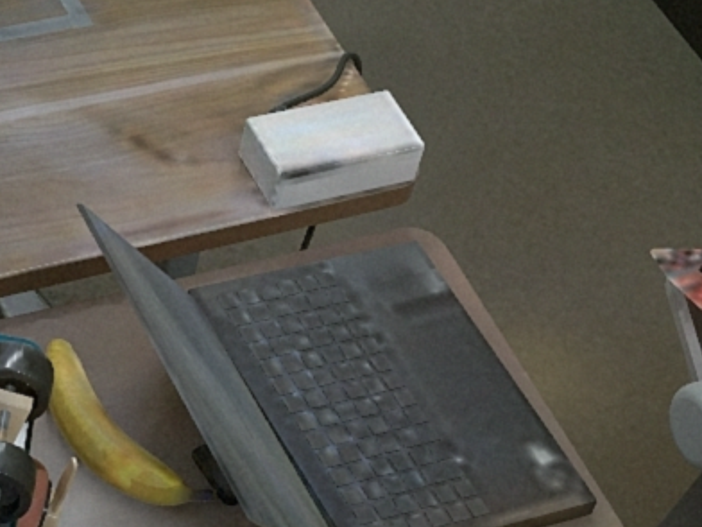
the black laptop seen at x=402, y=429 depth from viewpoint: 6.4ft.
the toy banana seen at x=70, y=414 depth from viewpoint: 6.2ft.
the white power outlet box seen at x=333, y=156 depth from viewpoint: 6.8ft.
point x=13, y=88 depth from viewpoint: 6.9ft.
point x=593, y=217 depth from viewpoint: 11.3ft.
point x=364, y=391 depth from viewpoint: 6.5ft.
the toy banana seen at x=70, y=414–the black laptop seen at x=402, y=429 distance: 0.9ft.
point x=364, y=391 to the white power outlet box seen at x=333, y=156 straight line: 0.7ft.
